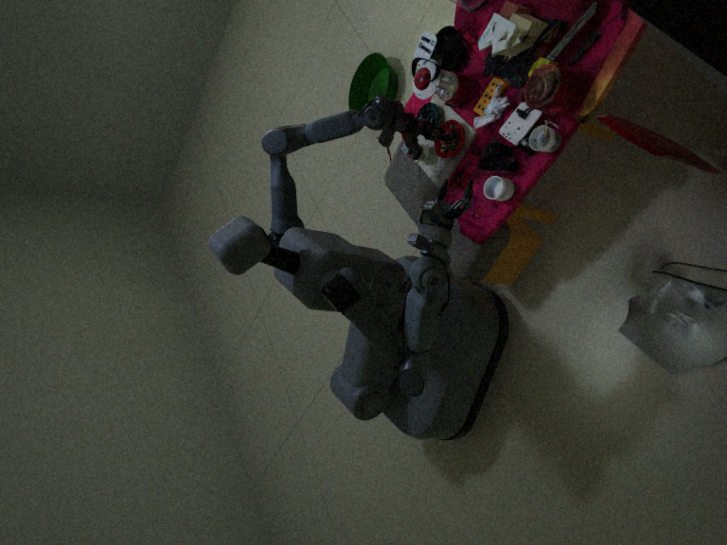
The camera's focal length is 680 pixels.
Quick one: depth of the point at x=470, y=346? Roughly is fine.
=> It's 2.3 metres away.
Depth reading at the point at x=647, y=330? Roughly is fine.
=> Roughly 2.0 metres from the viewpoint.
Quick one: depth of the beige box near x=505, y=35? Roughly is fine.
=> Around 2.1 metres.
